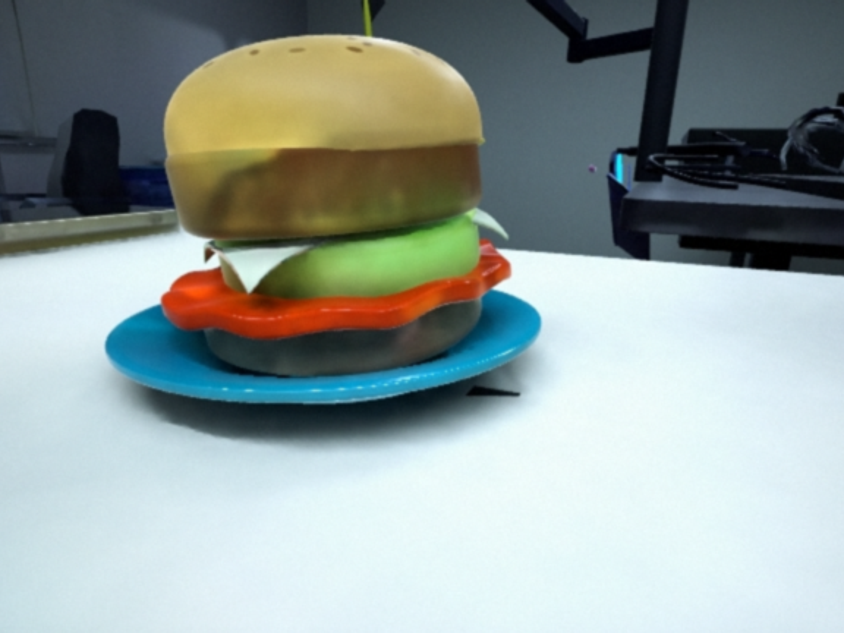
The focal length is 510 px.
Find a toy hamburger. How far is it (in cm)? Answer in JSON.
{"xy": [273, 88], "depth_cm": 8.5}
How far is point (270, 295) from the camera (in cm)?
10.0
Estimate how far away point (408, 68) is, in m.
0.092
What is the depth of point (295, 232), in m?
0.090
